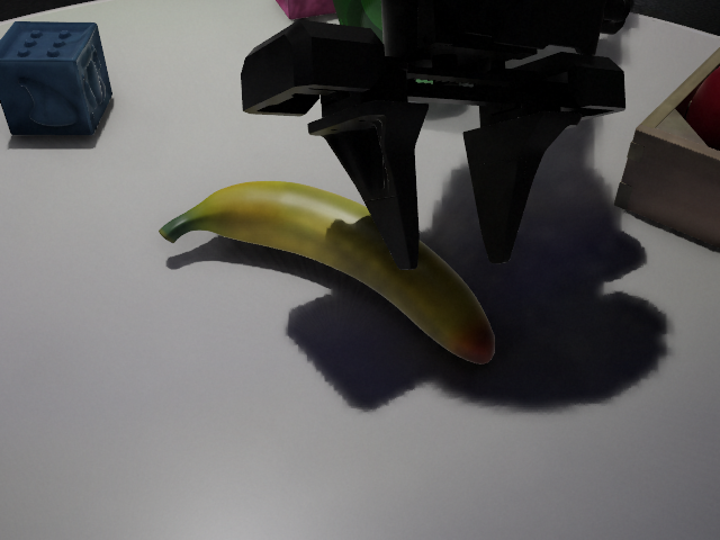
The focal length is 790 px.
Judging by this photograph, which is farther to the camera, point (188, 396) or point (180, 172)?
point (180, 172)

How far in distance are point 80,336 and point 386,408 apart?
15.3 centimetres

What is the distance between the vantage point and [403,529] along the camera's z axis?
30.9 centimetres

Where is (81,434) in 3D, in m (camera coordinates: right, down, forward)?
(-0.120, 0.071, 0.341)

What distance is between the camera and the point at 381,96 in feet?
1.08

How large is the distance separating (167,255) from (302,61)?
0.547ft

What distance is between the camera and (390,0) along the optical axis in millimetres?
359

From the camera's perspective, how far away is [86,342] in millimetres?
381

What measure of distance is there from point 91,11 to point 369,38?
426 millimetres

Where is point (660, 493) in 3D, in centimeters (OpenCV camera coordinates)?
(12.2, 9.1, 32.2)

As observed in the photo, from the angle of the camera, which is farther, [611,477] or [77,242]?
[77,242]

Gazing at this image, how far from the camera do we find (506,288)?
0.41m

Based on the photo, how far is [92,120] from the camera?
51.9 centimetres

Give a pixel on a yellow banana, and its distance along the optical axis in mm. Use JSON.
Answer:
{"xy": [259, 207], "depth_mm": 410}

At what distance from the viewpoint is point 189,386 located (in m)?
0.36

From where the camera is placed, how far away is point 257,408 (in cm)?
35.2

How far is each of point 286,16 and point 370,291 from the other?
338 mm

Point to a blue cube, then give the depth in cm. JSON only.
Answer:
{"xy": [62, 61], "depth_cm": 47.9}

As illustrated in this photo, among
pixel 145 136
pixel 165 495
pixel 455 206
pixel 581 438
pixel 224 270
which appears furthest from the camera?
pixel 145 136
